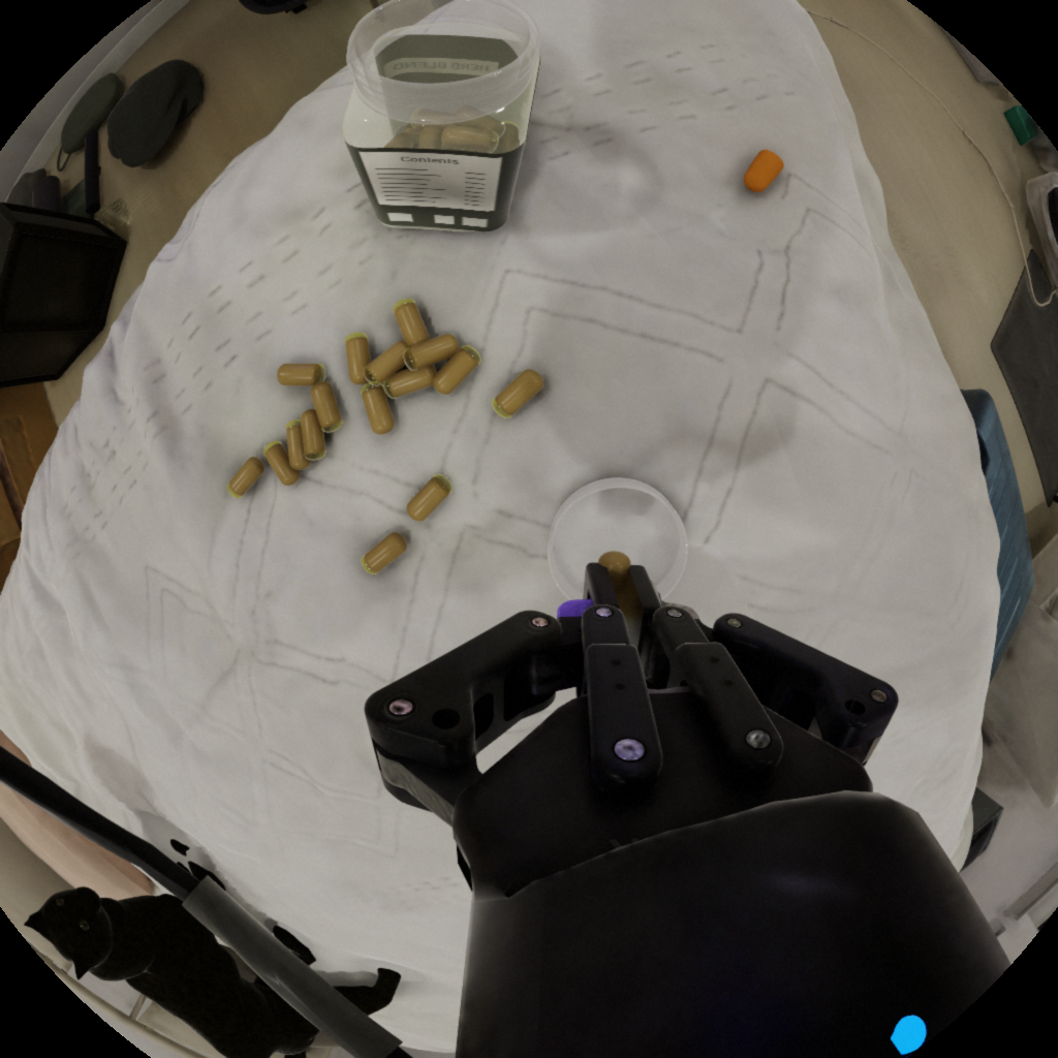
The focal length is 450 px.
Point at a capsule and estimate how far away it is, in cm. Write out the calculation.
Location: (468, 362)
Endpoints: (437, 390), (476, 349)
Size in pixels = √((476 - 437)² + (390 - 349)²) = 57 px
Real size ≈ 2.7 cm
Depth = focal length × real size / size in pixels = 450 × 2.7 / 57 = 21.3 cm
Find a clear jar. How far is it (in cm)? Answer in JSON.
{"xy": [407, 148], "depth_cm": 11.5}
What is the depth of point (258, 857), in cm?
32.3
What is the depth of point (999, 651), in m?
0.622
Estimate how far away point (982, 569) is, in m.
0.218
